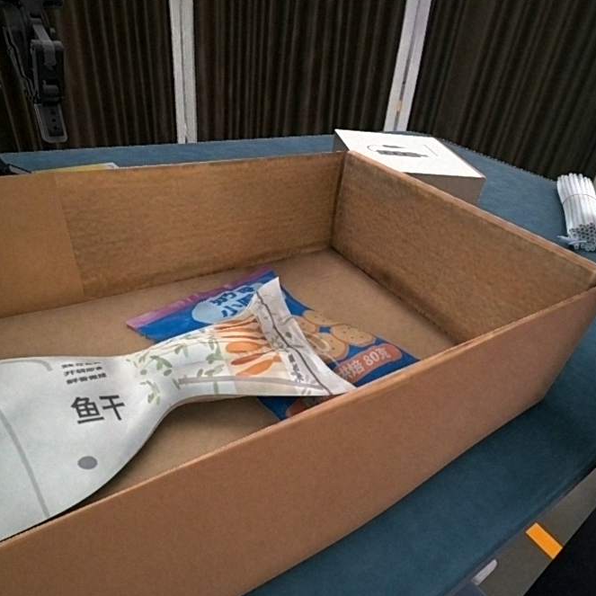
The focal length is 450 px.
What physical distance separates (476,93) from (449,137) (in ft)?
0.380

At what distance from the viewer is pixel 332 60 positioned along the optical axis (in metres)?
1.084

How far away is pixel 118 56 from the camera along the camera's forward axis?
3.100 feet

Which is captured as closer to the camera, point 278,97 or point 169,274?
point 169,274

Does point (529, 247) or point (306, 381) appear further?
point (529, 247)

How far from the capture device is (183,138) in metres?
1.114

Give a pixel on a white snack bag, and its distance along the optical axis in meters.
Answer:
(111, 404), 0.237 meters

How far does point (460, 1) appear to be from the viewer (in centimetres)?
99.7

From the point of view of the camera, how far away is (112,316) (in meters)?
0.343

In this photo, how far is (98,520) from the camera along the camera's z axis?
0.400 ft

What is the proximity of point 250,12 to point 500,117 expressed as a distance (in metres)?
0.613

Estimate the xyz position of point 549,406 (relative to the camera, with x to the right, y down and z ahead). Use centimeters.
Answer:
(17.8, 7.7, 30.7)

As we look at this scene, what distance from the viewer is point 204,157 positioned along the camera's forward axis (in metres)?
0.699

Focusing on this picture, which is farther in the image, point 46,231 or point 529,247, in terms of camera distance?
point 46,231

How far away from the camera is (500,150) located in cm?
106.9

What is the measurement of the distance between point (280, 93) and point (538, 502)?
3.512ft

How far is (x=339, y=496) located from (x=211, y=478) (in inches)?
2.98

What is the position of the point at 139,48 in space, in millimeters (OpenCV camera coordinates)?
(-330, -520, 965)
